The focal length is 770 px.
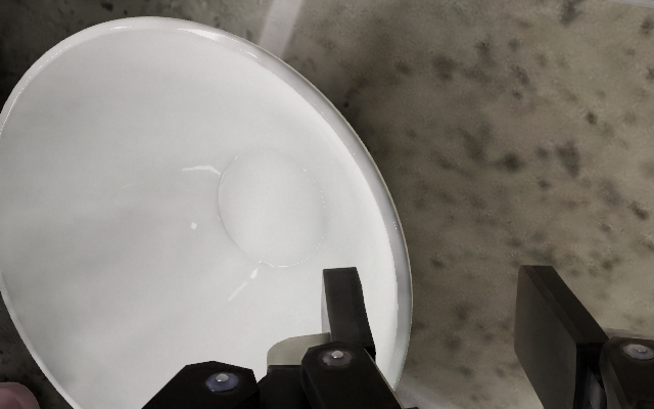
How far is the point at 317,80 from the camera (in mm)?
233

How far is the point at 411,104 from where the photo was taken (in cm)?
22.3

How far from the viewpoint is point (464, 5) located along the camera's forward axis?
0.685 ft

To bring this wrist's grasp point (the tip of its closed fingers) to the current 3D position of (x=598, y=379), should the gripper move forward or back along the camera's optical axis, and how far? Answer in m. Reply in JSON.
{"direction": "back", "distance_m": 0.043}

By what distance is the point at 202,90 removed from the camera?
22.0 cm

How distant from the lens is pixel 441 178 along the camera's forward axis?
226 millimetres

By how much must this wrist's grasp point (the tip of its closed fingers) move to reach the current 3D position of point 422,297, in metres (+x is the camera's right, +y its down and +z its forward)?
(0.006, 0.006, 0.069)

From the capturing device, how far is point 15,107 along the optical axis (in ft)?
0.669

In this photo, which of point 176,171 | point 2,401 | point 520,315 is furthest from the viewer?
point 2,401

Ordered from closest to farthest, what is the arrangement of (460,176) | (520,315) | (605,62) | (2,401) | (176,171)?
(520,315) < (605,62) < (460,176) < (176,171) < (2,401)

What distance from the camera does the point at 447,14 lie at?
0.211 meters

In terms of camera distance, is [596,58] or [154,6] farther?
[154,6]

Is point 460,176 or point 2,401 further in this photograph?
point 2,401

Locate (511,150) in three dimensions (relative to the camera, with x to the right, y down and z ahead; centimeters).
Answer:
(5.2, -1.5, 21.5)

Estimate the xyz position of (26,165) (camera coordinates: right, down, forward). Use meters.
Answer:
(-0.086, -0.011, 0.219)

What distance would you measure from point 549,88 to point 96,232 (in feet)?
0.468

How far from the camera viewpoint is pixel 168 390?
0.115 metres

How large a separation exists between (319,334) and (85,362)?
0.387 ft

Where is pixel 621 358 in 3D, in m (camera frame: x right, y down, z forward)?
(0.048, 0.025, 0.124)

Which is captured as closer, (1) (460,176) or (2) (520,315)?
(2) (520,315)

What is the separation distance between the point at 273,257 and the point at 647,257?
113 millimetres

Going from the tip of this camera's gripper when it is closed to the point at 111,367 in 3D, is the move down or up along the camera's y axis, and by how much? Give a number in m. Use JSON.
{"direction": "down", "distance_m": 0.028}

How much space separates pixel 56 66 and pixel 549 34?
12.8 centimetres

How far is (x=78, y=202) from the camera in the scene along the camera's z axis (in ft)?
0.771

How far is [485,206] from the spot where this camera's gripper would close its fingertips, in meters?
0.060
